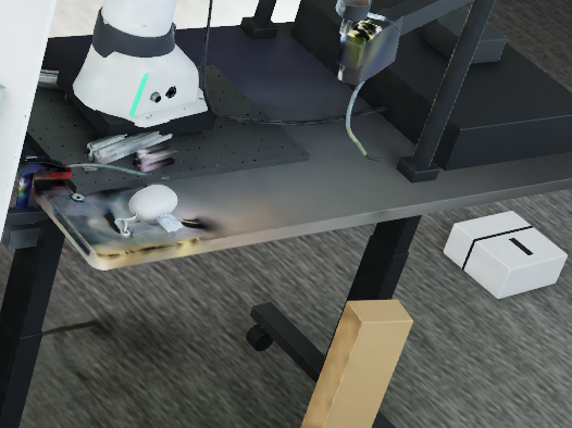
1. the long tan box located at (337, 412) vs the white mouse located at (150, 204), which is further away
The long tan box
2. What distance separates point (474, 98) from the camera? Spell it out.
Two hundred eighty-one centimetres
3. How much distance separates the camera from point (200, 210)? Spell it out.
Two hundred forty-two centimetres
4. What depth would a depth sensor at the camera report for point (197, 196)? Spell it out.
Two hundred forty-five centimetres
5. What's the distance to point (168, 47) from the camera position? Spell it out.
Two hundred forty-six centimetres
6. From where the camera sits, does point (114, 241) lie nearer than point (501, 85)?
Yes
